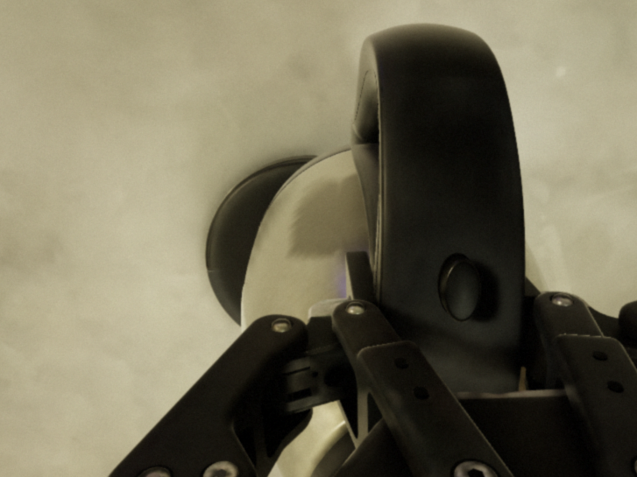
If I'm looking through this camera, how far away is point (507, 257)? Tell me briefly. Roughly 124 mm.
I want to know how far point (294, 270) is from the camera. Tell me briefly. About 203 mm.
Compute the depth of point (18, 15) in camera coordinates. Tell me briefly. Looks like 337 mm.
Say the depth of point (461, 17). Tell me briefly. Close to 337 mm.
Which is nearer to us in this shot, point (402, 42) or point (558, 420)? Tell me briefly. Point (558, 420), by the look of it.
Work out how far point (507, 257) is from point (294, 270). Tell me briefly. Roughly 97 mm.
